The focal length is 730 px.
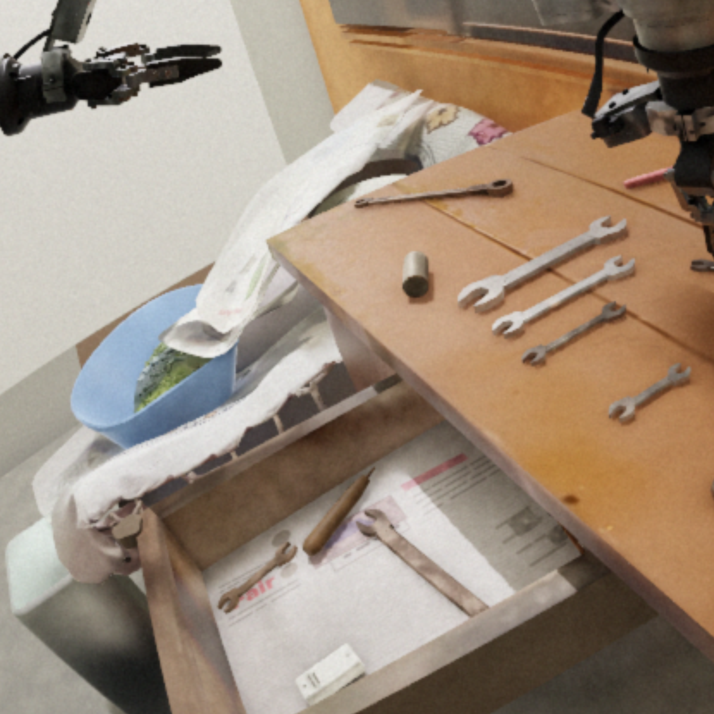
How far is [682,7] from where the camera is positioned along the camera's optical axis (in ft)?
1.148

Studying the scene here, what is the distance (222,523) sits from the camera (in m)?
0.608

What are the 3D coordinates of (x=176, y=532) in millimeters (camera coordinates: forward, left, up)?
(593, 156, -141)

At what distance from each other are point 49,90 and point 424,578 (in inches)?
19.60

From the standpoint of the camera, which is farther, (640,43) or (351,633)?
(351,633)

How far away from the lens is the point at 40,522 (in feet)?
3.338

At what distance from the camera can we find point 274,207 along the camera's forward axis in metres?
1.298

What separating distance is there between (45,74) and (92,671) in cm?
79.9

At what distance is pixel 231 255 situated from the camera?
1328 millimetres

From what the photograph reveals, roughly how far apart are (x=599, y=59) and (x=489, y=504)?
34.2 centimetres

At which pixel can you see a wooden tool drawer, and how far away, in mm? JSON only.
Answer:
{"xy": [389, 709], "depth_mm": 392}

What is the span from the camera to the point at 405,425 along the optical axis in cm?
64.0

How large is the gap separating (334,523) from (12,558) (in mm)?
643

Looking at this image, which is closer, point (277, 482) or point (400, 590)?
point (400, 590)

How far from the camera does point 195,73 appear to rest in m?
0.561

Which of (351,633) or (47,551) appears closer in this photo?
(351,633)

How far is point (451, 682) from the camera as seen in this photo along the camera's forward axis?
39.8 cm

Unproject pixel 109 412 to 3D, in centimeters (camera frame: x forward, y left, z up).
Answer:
(124.0, 43.8, -8.4)
